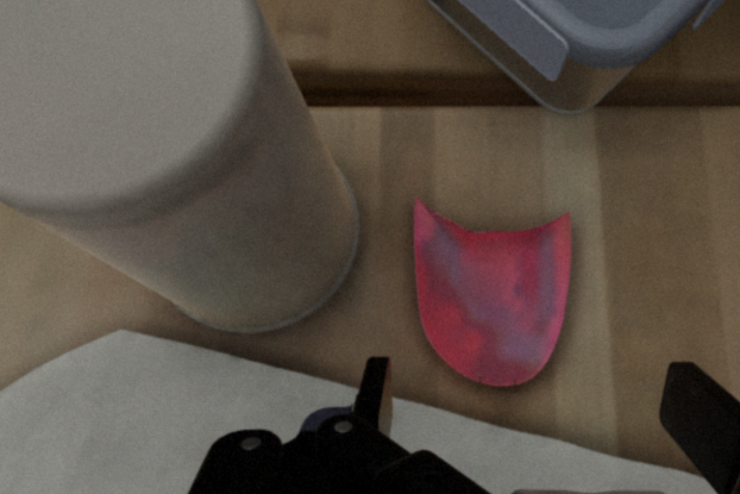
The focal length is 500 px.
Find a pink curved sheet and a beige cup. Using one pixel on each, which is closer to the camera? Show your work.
Pink curved sheet: pixel (472, 289), depth ~ 22.8 cm
Beige cup: pixel (132, 138), depth ~ 11.2 cm
Compare the depths: 11.2 < 22.8
Closer: beige cup
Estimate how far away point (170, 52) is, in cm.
11.6
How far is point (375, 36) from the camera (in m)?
0.254
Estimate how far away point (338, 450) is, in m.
0.102
